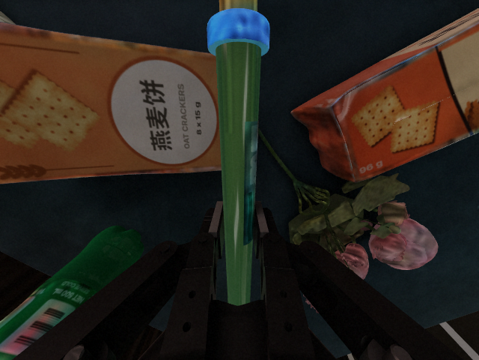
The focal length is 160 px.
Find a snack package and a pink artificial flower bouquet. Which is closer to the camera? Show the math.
Snack package: pixel (350, 132), depth: about 13.2 cm
Pink artificial flower bouquet: pixel (394, 235), depth: about 16.4 cm
Depths: 13.2 < 16.4
Answer: snack package
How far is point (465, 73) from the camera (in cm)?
11.6
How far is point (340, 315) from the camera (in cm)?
6.3
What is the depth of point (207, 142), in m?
0.144
